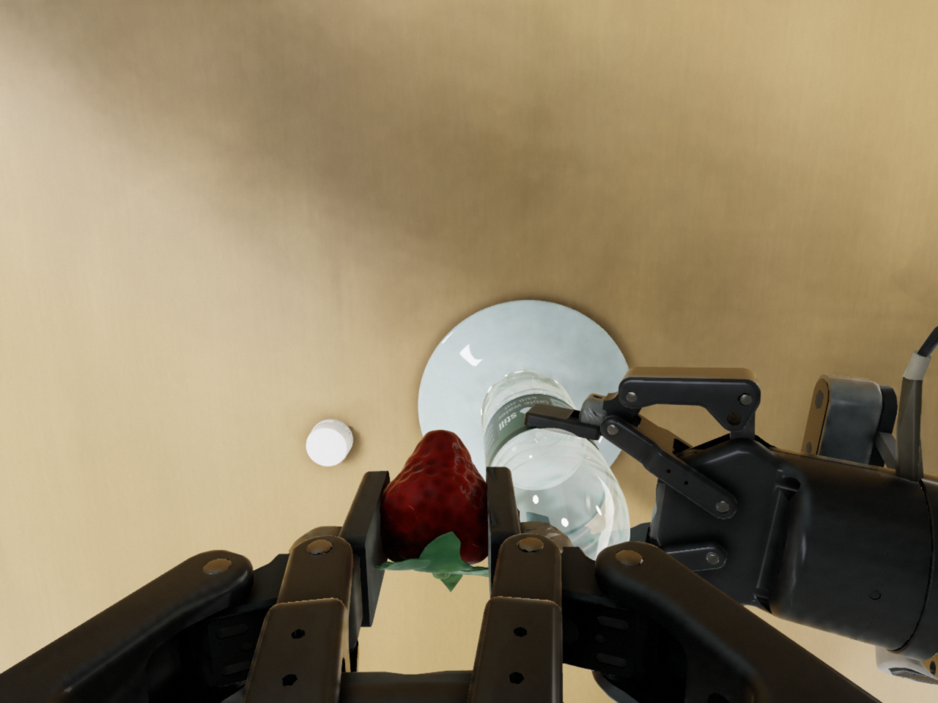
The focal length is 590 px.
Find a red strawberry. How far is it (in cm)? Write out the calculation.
Pixel: (446, 479)
Edge pixels: (431, 572), (445, 430)
Span in the image = √((445 − 431)² + (572 − 430)²) = 143 px
Physical span ≈ 3.6 cm
Distance = focal length × physical span / span in the image = 590 × 3.6 / 143 = 14.9 cm
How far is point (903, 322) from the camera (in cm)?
41.2
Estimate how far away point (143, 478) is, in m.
0.44
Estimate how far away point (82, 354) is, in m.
0.42
